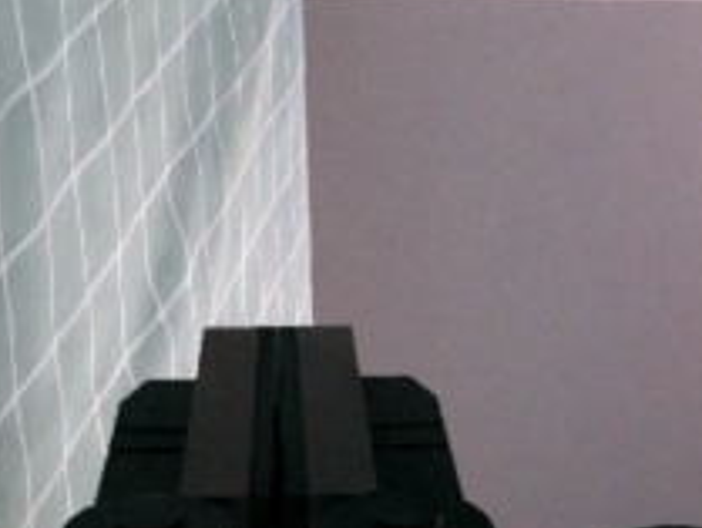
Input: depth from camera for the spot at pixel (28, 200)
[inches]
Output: Roughly 22.7 inches from the viewpoint.
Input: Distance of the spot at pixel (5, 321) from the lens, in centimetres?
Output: 56.4 centimetres, roughly.
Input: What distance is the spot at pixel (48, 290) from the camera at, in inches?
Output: It's roughly 23.7 inches from the lens.
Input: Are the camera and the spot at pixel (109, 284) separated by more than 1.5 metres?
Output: nope
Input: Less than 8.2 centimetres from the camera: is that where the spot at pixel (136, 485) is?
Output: nope
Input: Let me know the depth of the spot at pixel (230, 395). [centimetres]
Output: About 14.2 centimetres.
